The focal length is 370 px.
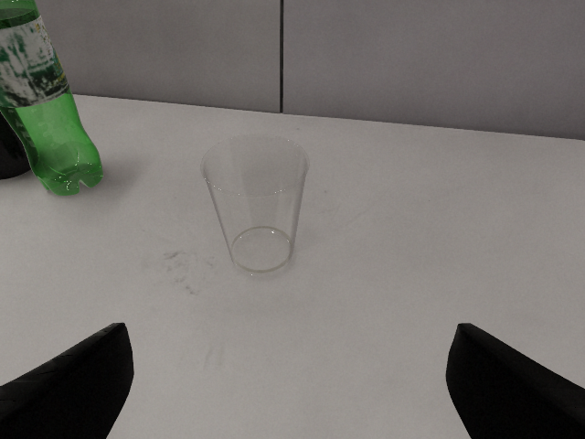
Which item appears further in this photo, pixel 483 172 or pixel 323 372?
pixel 483 172

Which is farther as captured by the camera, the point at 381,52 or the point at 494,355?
the point at 381,52

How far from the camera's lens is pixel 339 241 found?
33.2 cm

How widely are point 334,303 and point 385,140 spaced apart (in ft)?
0.83

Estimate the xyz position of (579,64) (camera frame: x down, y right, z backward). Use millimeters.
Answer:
(-174, 322, -414)

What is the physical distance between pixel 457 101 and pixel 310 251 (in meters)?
0.29

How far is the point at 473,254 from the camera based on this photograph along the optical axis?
322mm

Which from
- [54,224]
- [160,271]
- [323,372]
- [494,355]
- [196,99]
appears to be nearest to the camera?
[494,355]

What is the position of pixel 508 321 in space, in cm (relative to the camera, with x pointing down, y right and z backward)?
(7.6, 16.1, -27.5)

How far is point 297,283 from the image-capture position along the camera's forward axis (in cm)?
29.8

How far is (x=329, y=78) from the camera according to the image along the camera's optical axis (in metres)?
0.46

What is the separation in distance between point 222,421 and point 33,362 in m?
0.14

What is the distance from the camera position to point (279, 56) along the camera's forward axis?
1.488ft

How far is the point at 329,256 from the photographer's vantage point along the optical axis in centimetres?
32.0

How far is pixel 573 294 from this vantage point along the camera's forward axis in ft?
0.96

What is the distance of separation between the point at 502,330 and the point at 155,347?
9.79 inches

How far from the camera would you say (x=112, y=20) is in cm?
46.2
